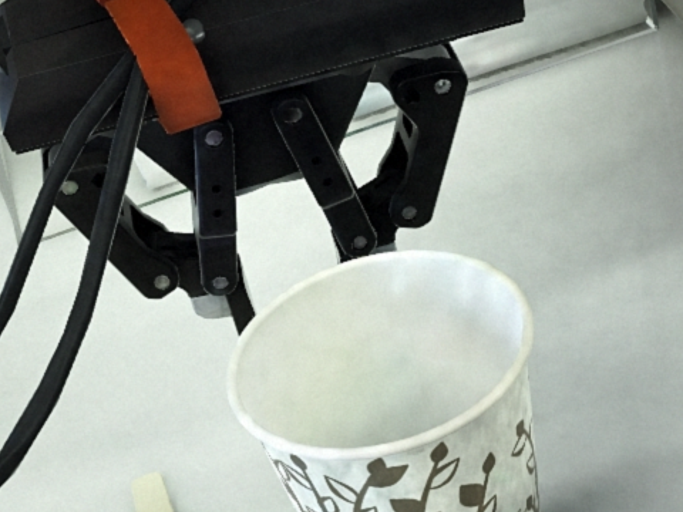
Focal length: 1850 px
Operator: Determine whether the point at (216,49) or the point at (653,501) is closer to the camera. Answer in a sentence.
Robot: That would be the point at (216,49).
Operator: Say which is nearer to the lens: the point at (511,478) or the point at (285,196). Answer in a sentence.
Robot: It's the point at (511,478).
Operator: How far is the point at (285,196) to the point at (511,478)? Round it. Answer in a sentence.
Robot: The distance is about 31 centimeters.
